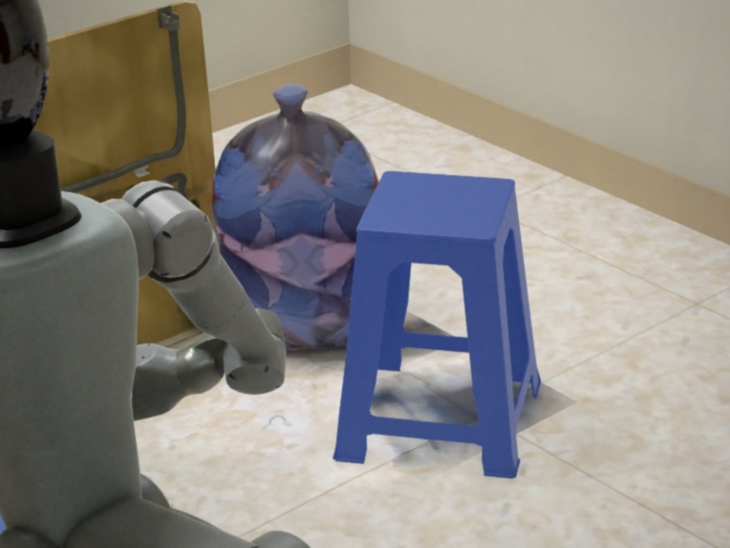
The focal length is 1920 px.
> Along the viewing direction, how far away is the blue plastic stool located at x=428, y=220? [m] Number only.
3.2
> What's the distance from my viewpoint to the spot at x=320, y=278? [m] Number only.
3.6
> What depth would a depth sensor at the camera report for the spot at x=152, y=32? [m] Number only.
3.5
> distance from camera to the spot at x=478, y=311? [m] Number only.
3.2
